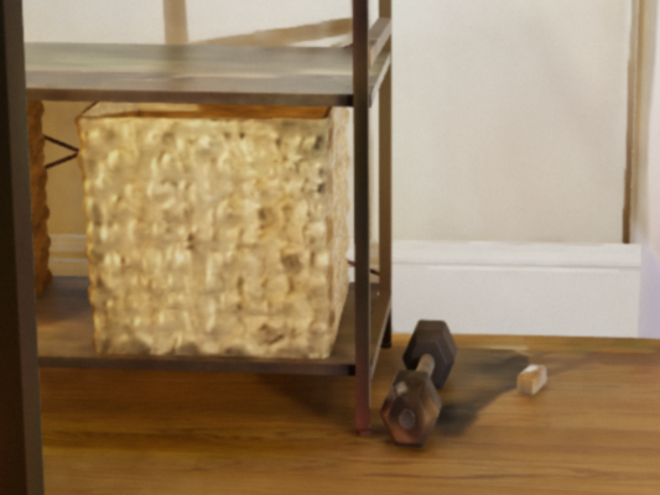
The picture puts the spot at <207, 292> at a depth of 1.7 m.
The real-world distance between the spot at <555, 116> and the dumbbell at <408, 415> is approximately 0.5 m.
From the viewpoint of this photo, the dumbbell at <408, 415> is 1.7 m away.
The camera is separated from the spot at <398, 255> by 2.0 m.
